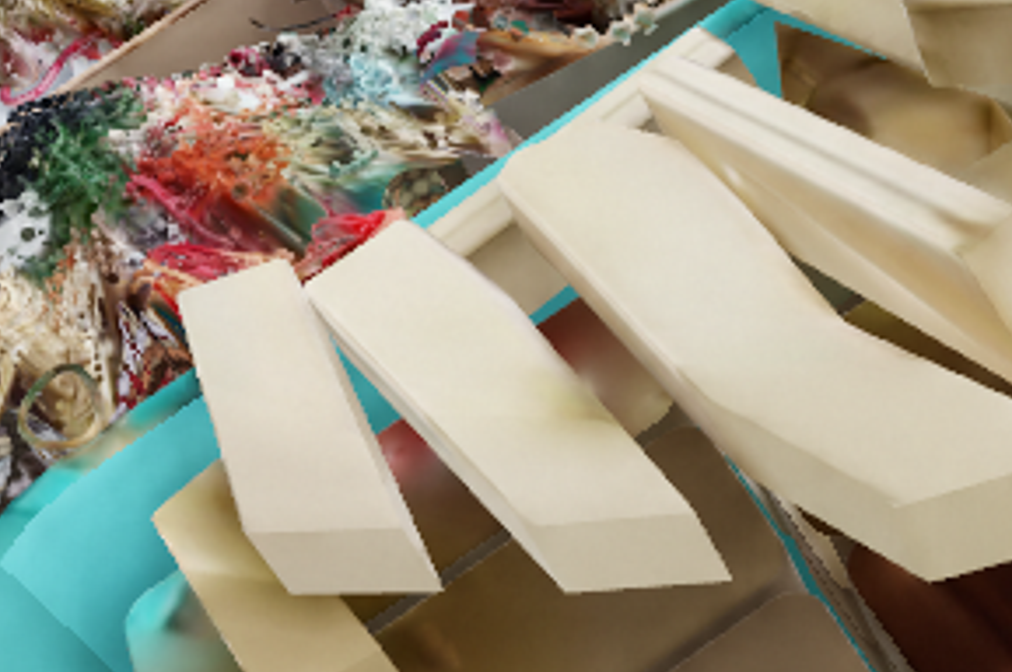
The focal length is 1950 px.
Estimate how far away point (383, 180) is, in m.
0.50
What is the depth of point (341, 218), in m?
0.48
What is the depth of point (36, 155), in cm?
57.7
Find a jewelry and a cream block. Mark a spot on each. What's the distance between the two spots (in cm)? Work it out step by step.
Jewelry: at (68, 159), depth ≈ 56.5 cm
Cream block: at (323, 544), depth ≈ 38.6 cm
Gap in the image plane ≈ 9.6 cm
Depth gap = 56.5 − 38.6 = 17.9 cm
Straight-line distance = √(gap in the image plane² + depth gap²) = √(9.6² + 17.9²) = 20.3 cm
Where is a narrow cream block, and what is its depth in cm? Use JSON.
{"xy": [488, 407], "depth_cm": 38.7}
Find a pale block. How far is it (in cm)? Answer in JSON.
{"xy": [891, 257], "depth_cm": 37.1}
